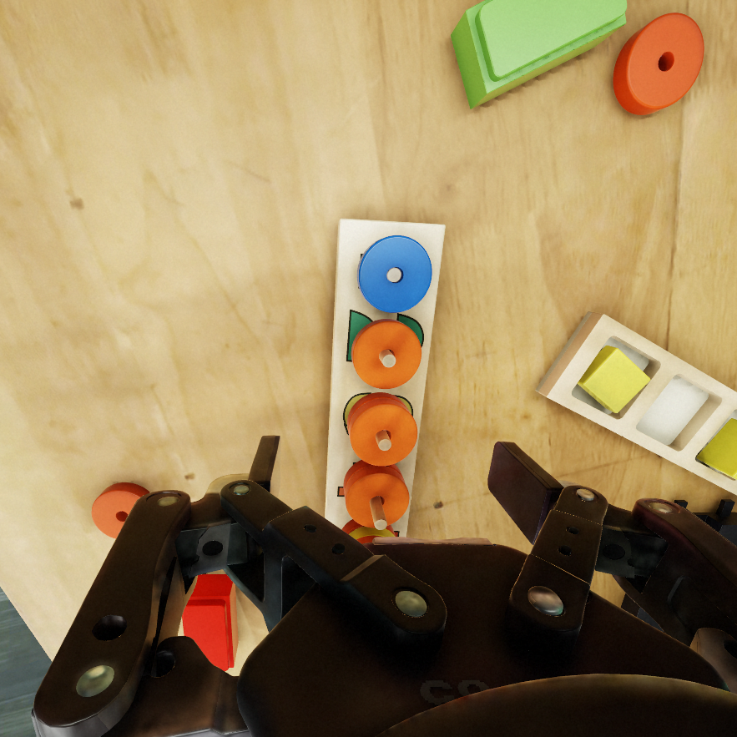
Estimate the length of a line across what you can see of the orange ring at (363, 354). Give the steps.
Physical size: about 3.7 cm
Opposite edges: (386, 318), (386, 388)
Size in pixels = 388 - 318 = 70 px
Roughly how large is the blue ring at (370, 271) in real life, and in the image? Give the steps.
Physical size: about 3.6 cm
Opposite edges: (394, 235), (394, 312)
Size in pixels = 312 - 235 = 77 px
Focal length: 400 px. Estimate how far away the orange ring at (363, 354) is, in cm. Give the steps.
Depth = focal length * physical size / size in pixels = 400 * 3.7 / 70 = 21.1 cm
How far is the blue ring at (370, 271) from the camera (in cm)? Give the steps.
Depth = focal length * physical size / size in pixels = 400 * 3.6 / 77 = 18.7 cm
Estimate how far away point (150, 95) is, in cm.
18.5
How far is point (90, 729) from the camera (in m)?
0.06
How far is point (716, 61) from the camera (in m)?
0.19
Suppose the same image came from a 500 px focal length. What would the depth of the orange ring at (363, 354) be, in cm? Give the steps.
Depth = focal length * physical size / size in pixels = 500 * 3.7 / 70 = 26.4 cm
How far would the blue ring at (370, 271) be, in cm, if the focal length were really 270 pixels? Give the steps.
Depth = focal length * physical size / size in pixels = 270 * 3.6 / 77 = 12.6 cm
